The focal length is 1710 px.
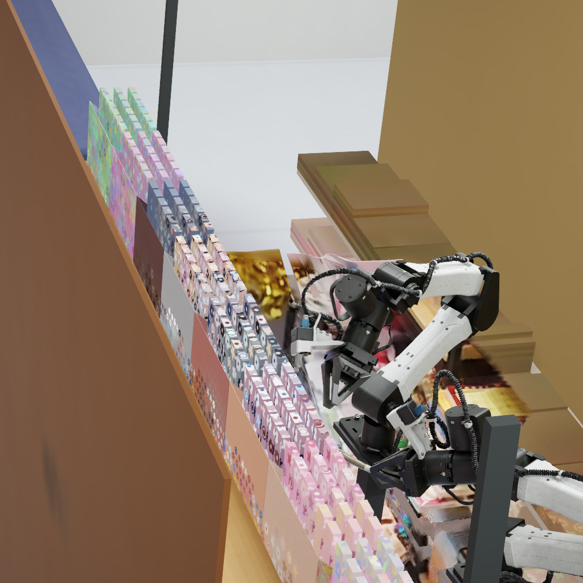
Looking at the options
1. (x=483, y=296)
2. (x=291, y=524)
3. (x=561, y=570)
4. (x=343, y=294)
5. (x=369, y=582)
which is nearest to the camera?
(x=369, y=582)

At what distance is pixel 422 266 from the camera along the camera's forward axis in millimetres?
3045

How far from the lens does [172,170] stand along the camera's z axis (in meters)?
3.260

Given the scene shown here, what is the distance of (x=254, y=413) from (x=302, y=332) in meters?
0.324

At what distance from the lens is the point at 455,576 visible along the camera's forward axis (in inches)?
113.03

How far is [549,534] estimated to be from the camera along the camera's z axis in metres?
2.699

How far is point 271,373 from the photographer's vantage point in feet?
8.673

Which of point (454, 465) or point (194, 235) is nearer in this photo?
point (454, 465)

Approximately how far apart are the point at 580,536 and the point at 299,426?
502 millimetres

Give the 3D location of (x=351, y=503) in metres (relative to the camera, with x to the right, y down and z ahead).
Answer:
(0.085, 0.298, 2.400)

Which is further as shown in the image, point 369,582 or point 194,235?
point 194,235

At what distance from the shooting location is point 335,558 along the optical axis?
2.293 m

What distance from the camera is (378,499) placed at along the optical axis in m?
3.218

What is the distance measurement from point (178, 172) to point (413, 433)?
76.7 cm

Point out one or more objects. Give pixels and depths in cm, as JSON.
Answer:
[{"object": "dark display box", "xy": [151, 243], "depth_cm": 312.2}, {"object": "pink-purple display box", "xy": [124, 206], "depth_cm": 331.9}, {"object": "reddish display box", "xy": [205, 358], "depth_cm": 280.0}, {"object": "tan display box", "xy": [287, 559], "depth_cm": 243.5}, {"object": "grey display box", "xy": [175, 297], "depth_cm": 297.0}]

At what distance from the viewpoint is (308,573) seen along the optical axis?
2.347 meters

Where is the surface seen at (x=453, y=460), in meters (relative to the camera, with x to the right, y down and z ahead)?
(0.261, 0.273, 2.750)

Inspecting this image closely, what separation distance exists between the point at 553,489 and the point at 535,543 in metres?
0.110
